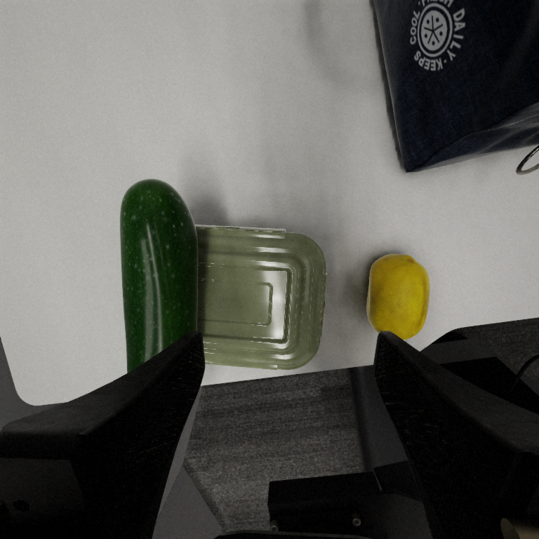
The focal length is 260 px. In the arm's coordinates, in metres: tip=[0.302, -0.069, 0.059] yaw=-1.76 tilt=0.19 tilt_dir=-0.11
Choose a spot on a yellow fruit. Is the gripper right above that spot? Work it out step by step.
Yellow fruit: pixel (392, 290)
Spot straight below the gripper: (288, 309)
Error right in the picture ≈ 0.076 m
Error up in the picture ≈ 0.011 m
Picture right, in the arm's axes = (cos(yaw), sin(yaw)) = (cos(-1.76), sin(-1.76)) = (-0.188, -0.982)
Picture up, in the arm's axes = (-sin(yaw), cos(yaw)) = (0.982, -0.188)
Move = error right × picture right + error up × picture up = 0.076 × (-0.188, -0.982) + 0.011 × (0.982, -0.188) = (-0.003, -0.077) m
Target = tip + move = (0.302, -0.069) + (-0.003, -0.077) = (0.299, -0.146) m
Length of the move = √((-0.003)² + (-0.077)²) = 0.077 m
Lined up (within 0.02 m)? 0.077 ≥ 0.02, so no
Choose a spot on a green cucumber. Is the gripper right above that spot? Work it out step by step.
Green cucumber: pixel (174, 282)
Spot straight below the gripper: (288, 309)
Error right in the picture ≈ -0.064 m
Error up in the picture ≈ 0.025 m
Picture right, in the arm's axes = (cos(yaw), sin(yaw)) = (cos(-1.76), sin(-1.76)) = (-0.188, -0.982)
Picture up, in the arm's axes = (-sin(yaw), cos(yaw)) = (0.982, -0.188)
Move = error right × picture right + error up × picture up = -0.064 × (-0.188, -0.982) + 0.025 × (0.982, -0.188) = (0.037, 0.058) m
Target = tip + move = (0.302, -0.069) + (0.037, 0.058) = (0.339, -0.011) m
Length of the move = √(0.037² + 0.058²) = 0.069 m
Lined up (within 0.02 m)? 0.069 ≥ 0.02, so no
